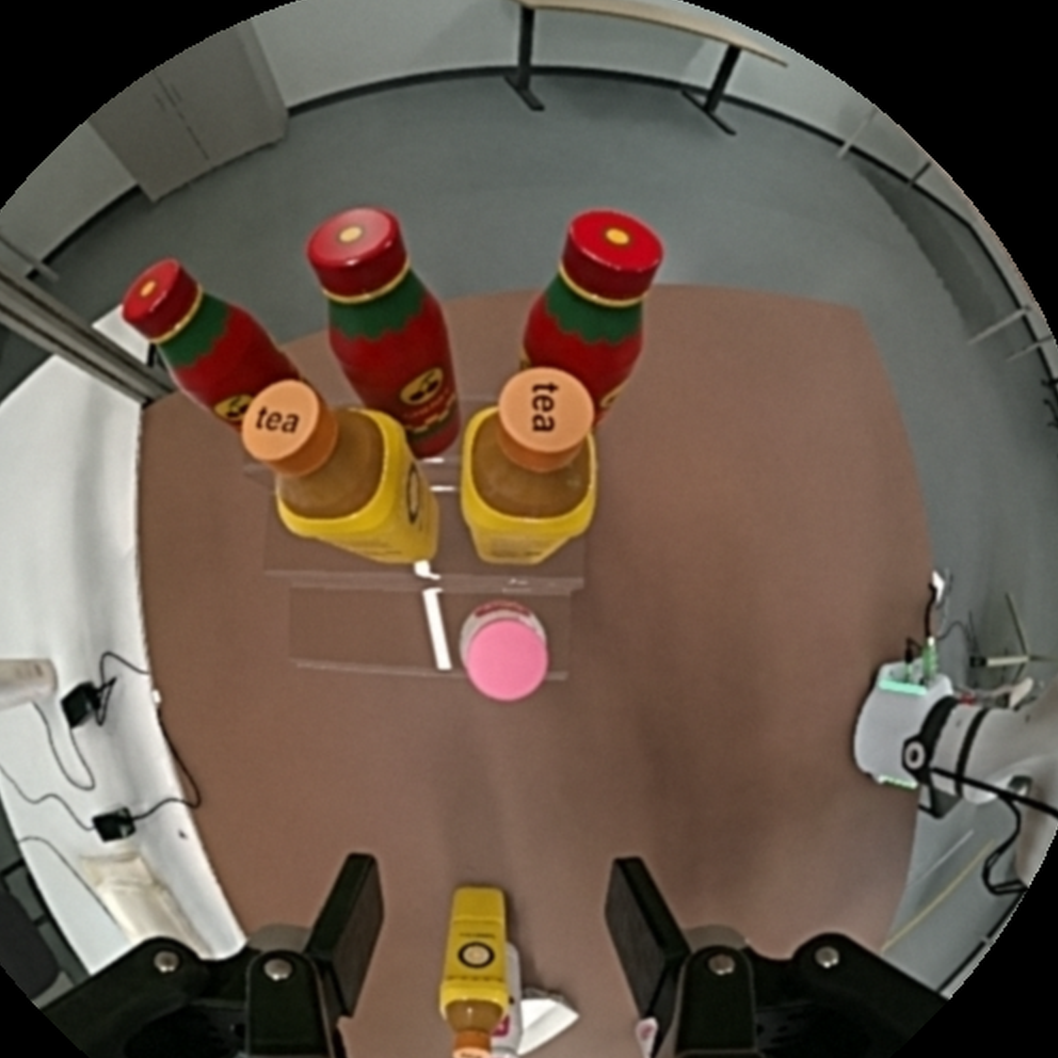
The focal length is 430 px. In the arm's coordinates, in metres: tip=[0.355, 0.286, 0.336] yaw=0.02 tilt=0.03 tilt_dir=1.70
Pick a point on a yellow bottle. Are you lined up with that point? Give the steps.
Yellow bottle: pixel (366, 467)
Where the gripper would land: (491, 676)
Gap right in the picture: about -0.051 m
Gap up in the picture: about 0.127 m
Picture right, in the arm's axes = (cos(yaw), sin(yaw)) = (cos(0.02), sin(0.02)) = (1.000, 0.020)
Picture up, in the arm's axes = (-sin(yaw), cos(yaw)) = (-0.020, 1.000)
Move = gap right * picture right + gap up * picture up = -0.051 * (1.000, 0.020) + 0.127 * (-0.020, 1.000) = (-0.054, 0.126) m
Target = tip + move = (0.355, 0.286) + (-0.054, 0.126) = (0.301, 0.412) m
Distance to move = sqrt((-0.054)^2 + 0.126^2) = 0.137 m
Lined up (within 0.02 m)? 0.137 >= 0.02, so no
